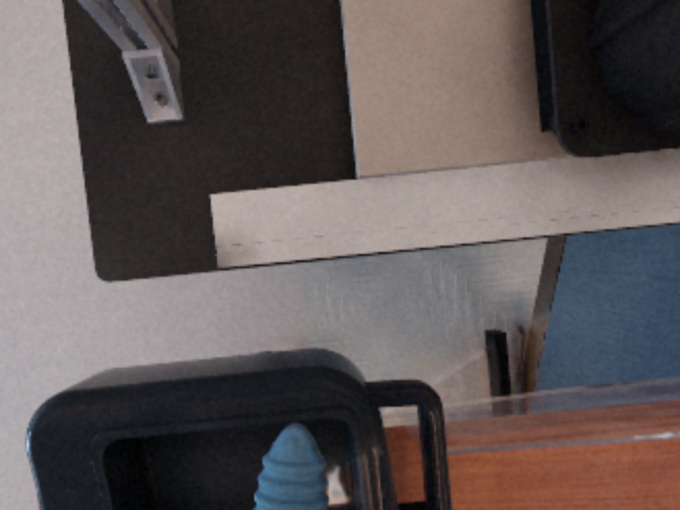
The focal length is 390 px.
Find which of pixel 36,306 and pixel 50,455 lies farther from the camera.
I think pixel 36,306.
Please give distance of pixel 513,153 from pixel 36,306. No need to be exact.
Somewhere around 102 cm.
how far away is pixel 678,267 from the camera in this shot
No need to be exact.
Pixel 678,267 sits about 51 cm away.
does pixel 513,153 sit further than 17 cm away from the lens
Yes.
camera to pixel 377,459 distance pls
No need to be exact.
Roughly 16 cm.
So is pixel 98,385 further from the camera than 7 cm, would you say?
Yes.
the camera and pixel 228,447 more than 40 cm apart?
No.
